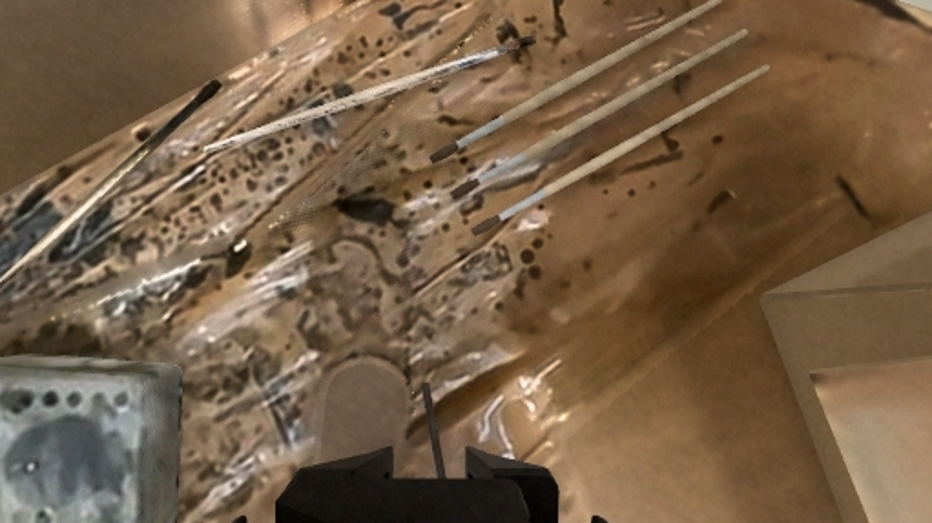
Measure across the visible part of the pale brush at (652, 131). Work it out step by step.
Physical span ≈ 17.8 cm
Endpoints: (472, 232), (769, 66)
Span in the image = √((769 − 472)² + (232 − 66)²) = 340 px
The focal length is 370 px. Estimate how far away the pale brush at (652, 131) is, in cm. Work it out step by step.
Depth = focal length × physical span ÷ span in the image = 370 × 17.8 ÷ 340 = 19.4 cm
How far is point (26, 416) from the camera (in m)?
0.164
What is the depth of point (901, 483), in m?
0.102
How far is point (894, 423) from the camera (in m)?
0.100
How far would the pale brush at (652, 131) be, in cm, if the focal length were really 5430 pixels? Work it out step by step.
Depth = focal length × physical span ÷ span in the image = 5430 × 17.8 ÷ 340 = 284.3 cm
